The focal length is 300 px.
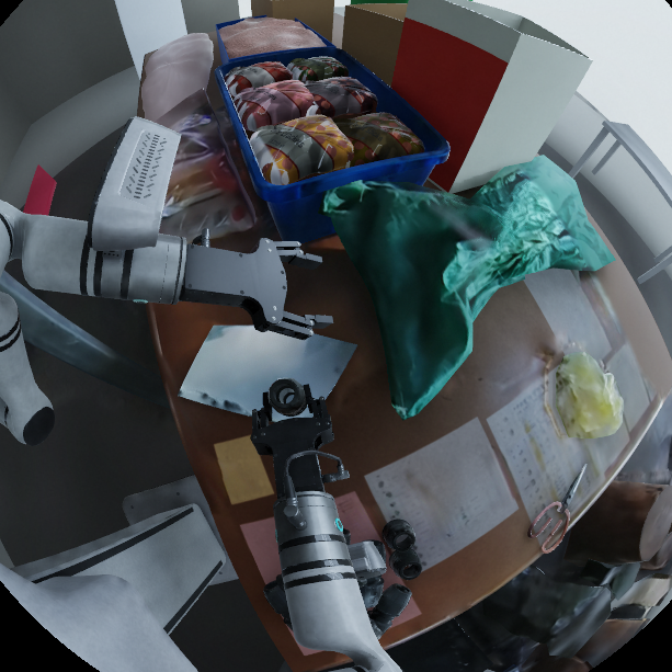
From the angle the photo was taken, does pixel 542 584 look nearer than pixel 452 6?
No

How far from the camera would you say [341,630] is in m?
0.138

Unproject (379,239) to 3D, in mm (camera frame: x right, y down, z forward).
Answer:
(61, -133, 402)

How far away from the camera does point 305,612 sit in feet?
0.501

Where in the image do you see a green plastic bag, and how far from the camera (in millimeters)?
[442,268], 390 millimeters

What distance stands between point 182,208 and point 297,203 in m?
0.215

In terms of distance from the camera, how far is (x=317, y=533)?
205 mm

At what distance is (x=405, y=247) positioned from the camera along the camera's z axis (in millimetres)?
397

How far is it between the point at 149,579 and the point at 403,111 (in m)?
1.080

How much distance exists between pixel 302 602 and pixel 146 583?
0.534 m

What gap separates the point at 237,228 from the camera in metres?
0.477

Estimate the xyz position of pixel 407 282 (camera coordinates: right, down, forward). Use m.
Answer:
(0.100, -0.074, 0.413)

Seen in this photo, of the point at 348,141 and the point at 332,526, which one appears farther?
the point at 348,141

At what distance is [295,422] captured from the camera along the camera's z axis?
1.047 ft

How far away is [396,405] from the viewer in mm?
375

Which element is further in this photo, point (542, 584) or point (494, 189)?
point (542, 584)

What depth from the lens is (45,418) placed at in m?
0.224

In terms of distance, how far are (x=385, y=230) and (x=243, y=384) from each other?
0.310 m
